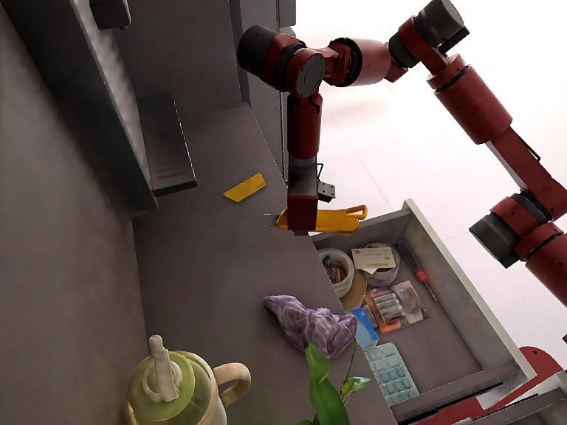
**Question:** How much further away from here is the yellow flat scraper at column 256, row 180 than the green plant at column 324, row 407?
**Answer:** 0.495 metres

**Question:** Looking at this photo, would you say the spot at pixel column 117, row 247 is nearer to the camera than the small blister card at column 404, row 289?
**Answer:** yep

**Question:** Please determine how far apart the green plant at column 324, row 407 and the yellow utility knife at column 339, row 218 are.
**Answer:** 0.354 metres

